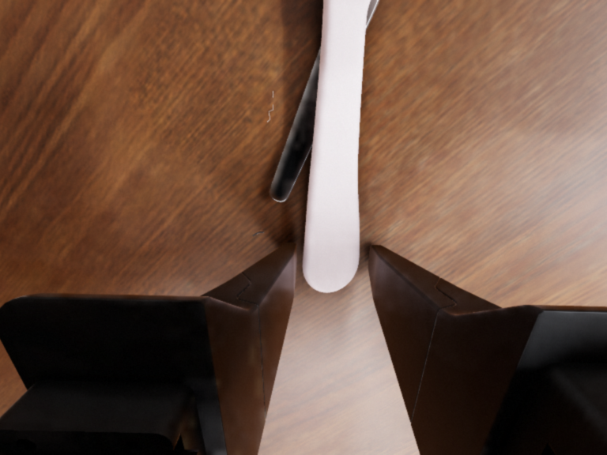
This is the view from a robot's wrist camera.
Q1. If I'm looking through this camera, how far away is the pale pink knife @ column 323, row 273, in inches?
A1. 4.2in

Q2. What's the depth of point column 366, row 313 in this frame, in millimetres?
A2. 123mm

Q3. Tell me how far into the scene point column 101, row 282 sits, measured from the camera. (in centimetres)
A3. 12.4cm

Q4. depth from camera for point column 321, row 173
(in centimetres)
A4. 8.9cm

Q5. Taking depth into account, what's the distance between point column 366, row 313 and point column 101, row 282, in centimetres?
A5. 11.4cm

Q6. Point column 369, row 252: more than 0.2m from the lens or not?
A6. no

